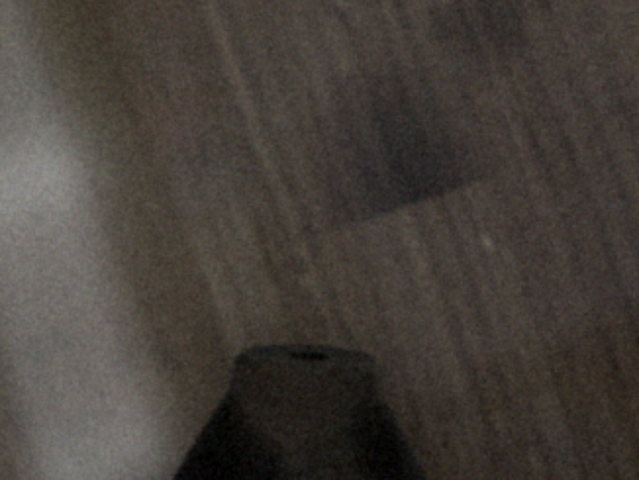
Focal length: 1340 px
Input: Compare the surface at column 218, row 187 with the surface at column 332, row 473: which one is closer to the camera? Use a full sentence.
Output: Of the surface at column 218, row 187 and the surface at column 332, row 473, the shallower in depth is the surface at column 332, row 473.
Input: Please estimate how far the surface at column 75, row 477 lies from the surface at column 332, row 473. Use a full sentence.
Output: The segment joining the surface at column 75, row 477 and the surface at column 332, row 473 has a length of 62 mm.
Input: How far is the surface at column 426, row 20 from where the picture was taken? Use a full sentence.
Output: The camera sees the surface at column 426, row 20 at a depth of 237 mm.
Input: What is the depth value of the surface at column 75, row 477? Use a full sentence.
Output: Along the camera's viewing axis, the surface at column 75, row 477 is 220 mm out.
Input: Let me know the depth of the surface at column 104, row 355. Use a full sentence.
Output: The distance between the lens and the surface at column 104, row 355 is 224 mm.
